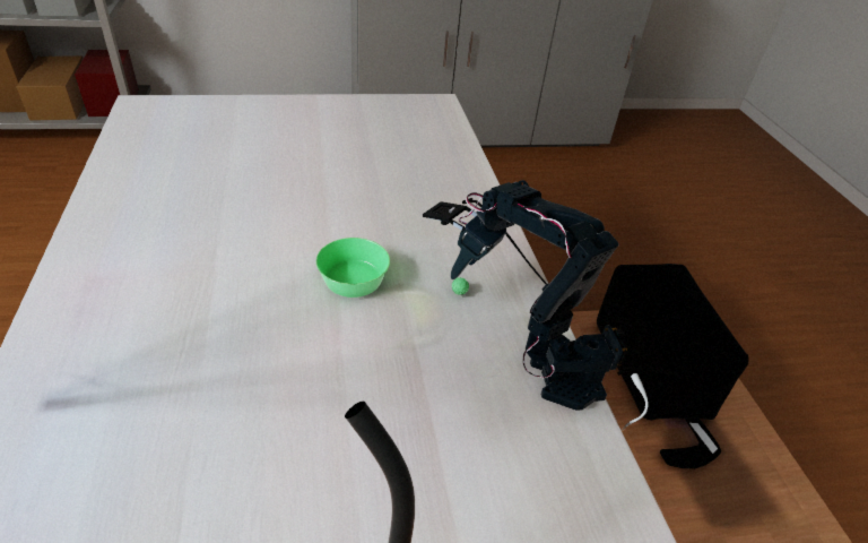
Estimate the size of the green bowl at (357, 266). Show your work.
Physical size: about 11.0 cm
Opposite edges: (317, 267), (388, 267)
Apparent size = 388 - 317 = 71 px
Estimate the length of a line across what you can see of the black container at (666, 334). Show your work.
Physical size: about 49.2 cm
Opposite edges: (629, 264), (712, 419)
Apparent size = sqrt((712 - 629)^2 + (419 - 264)^2) = 176 px
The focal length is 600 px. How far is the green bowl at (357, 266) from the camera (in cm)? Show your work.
Distance from the camera = focal length * physical size / apparent size = 600 * 11.0 / 71 = 93.0 cm
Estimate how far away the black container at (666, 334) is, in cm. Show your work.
Distance from the camera = focal length * physical size / apparent size = 600 * 49.2 / 176 = 167.7 cm
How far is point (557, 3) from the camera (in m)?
2.38
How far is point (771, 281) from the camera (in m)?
2.22
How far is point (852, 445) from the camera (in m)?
1.68
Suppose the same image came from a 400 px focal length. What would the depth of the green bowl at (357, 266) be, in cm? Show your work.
Distance from the camera = focal length * physical size / apparent size = 400 * 11.0 / 71 = 62.0 cm
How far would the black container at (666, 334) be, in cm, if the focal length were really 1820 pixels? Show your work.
Distance from the camera = focal length * physical size / apparent size = 1820 * 49.2 / 176 = 508.8 cm
